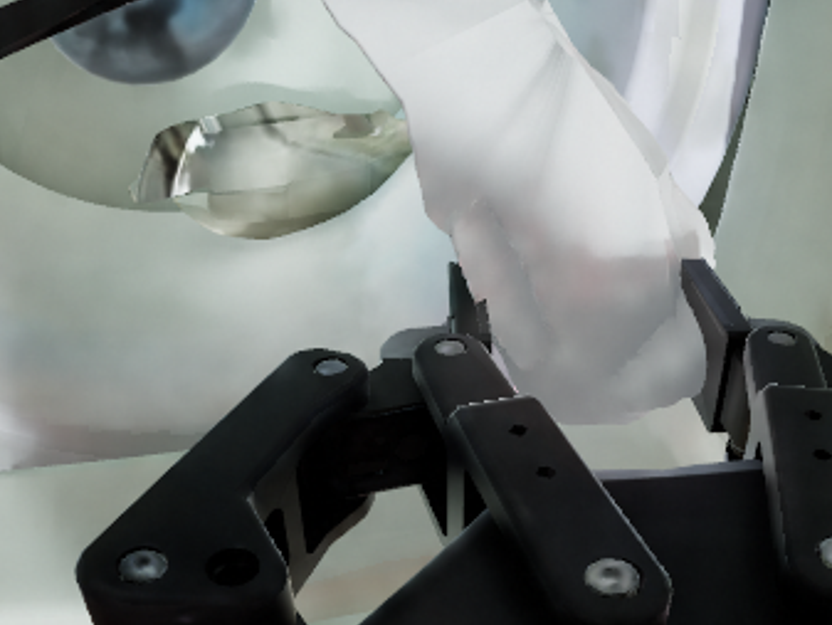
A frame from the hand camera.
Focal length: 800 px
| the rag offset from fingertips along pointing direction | 30.5 centimetres |
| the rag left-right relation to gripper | left |
